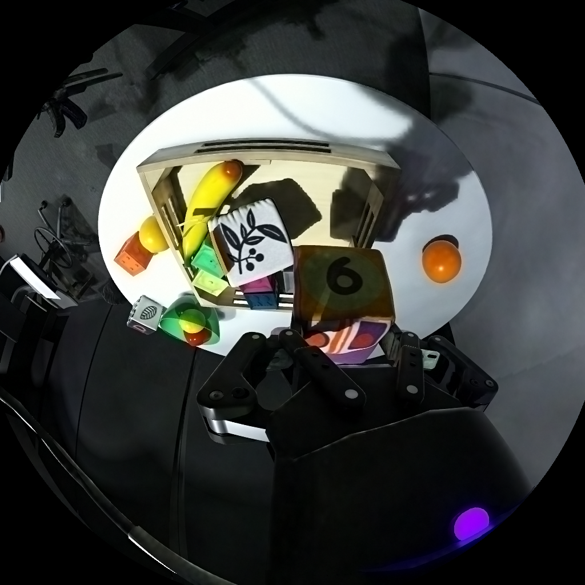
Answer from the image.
(1) How far off is the point at x=400, y=400 from whoever took this picture?
Solution: 6.7 cm
(2) Measure how far the orange fruit at pixel x=437, y=261 and the chair at pixel x=67, y=203 are from each other.
Solution: 205.3 cm
(3) whether the orange fruit at pixel x=437, y=261 is farther from the viewer than the small multicoloured box at pixel x=345, y=311
Return a boolean.
Solution: true
(4) Which is closer to where the photo was taken from, the lime block at pixel x=213, y=284 or the chair at pixel x=67, y=203?
Solution: the lime block
(5) Give the depth of the point at x=331, y=306 relative to the camera.
Solution: 13.8 cm
(6) Quick check: how far is the small multicoloured box at pixel x=345, y=311 from the lime block at pixel x=213, y=284?
Solution: 26.8 cm
